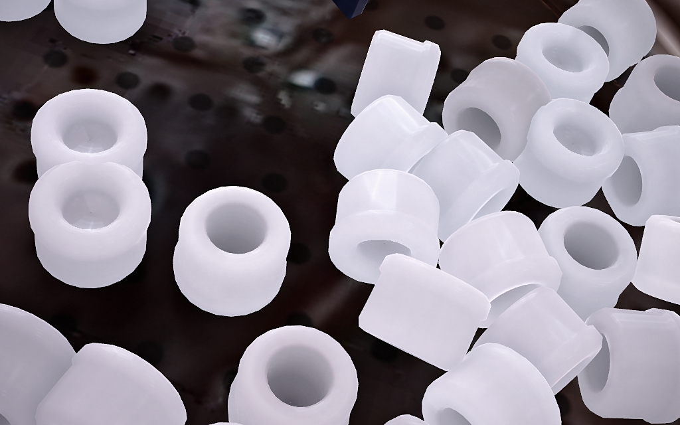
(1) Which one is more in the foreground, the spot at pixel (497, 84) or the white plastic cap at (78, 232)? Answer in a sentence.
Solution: The white plastic cap at (78, 232) is closer.
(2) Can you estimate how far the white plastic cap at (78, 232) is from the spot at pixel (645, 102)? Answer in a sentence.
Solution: My estimate is 14.4 cm.
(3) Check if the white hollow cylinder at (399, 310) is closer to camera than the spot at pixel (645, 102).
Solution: Yep.
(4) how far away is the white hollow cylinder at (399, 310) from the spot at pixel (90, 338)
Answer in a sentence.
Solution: They're about 6.2 cm apart.
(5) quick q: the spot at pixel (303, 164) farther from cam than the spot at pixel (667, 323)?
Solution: Yep.
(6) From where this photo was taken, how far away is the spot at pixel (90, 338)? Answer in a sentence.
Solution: The spot at pixel (90, 338) sits about 19.4 cm away.
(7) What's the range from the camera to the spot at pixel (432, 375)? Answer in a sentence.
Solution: I'd estimate 20.3 cm.
